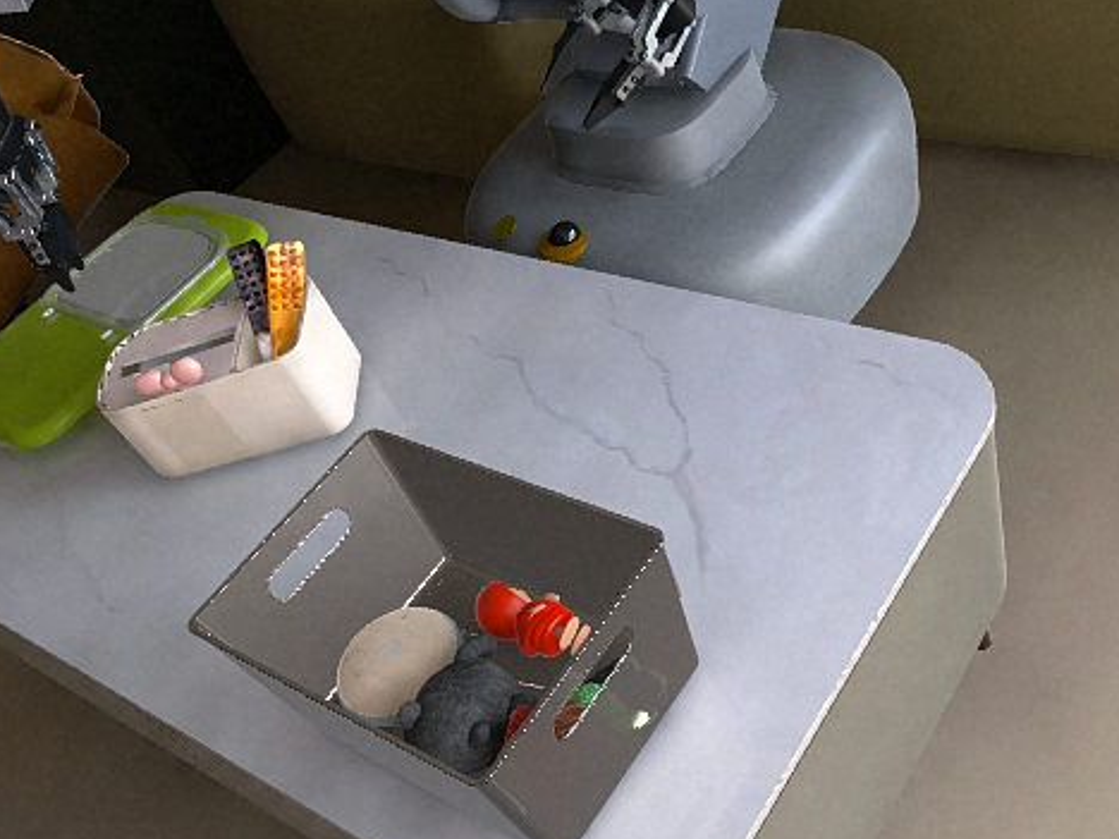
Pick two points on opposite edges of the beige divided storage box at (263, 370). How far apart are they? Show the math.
True span ≈ 23.0 cm
Edge pixels: (107, 416), (353, 345)
Span in pixels = √((353 - 107)² + (416 - 345)²) = 256 px
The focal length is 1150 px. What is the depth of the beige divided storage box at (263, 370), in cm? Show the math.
Depth = focal length · true span / span in pixels = 1150 · 23.0 / 256 = 103.3 cm
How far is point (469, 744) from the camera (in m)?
0.776
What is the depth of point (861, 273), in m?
1.450
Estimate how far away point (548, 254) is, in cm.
139.0
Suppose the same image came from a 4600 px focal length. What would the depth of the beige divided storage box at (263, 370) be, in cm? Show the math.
Depth = focal length · true span / span in pixels = 4600 · 23.0 / 256 = 413.3 cm
